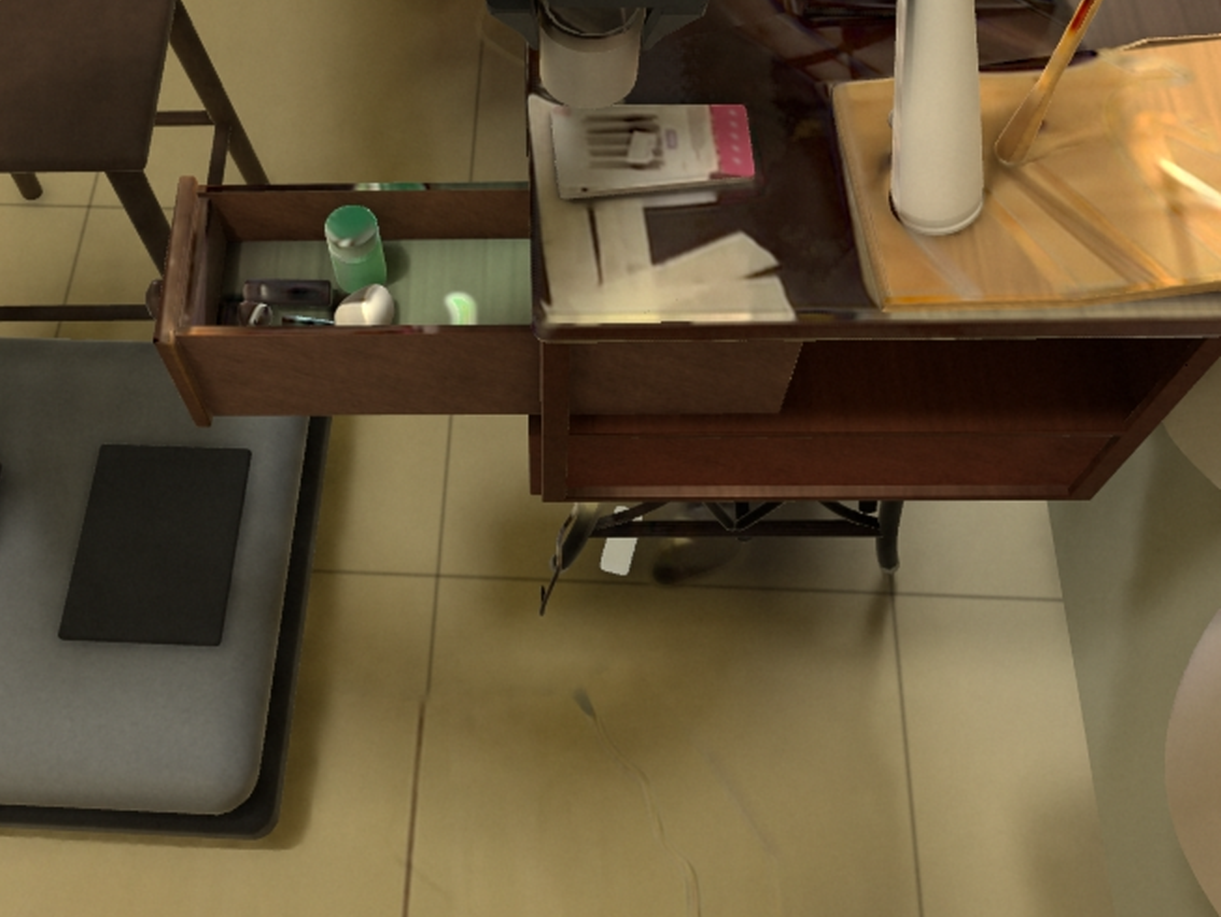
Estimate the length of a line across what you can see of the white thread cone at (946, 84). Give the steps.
Real size ≈ 3.9 cm
Edge pixels: (894, 84), (980, 84)
Size in pixels = 980 - 894 = 86 px
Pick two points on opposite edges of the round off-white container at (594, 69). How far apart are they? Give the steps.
Real size ≈ 4.9 cm
Edge pixels: (539, 67), (636, 71)
Size in pixels = sqrt((636 - 539)^2 + (71 - 67)^2) = 97 px
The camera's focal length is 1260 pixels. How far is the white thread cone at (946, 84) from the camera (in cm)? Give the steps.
Distance = focal length * real size / size in pixels = 1260 * 3.9 / 86 = 57.1 cm
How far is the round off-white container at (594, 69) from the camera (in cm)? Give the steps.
Distance = focal length * real size / size in pixels = 1260 * 4.9 / 97 = 63.6 cm
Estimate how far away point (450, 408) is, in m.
0.750
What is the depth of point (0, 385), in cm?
127.1
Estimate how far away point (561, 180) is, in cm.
66.2
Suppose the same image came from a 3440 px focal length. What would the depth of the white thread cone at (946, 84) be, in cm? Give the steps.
Distance = focal length * real size / size in pixels = 3440 * 3.9 / 86 = 156.0 cm
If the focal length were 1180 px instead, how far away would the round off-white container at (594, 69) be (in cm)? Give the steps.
Distance = focal length * real size / size in pixels = 1180 * 4.9 / 97 = 59.6 cm
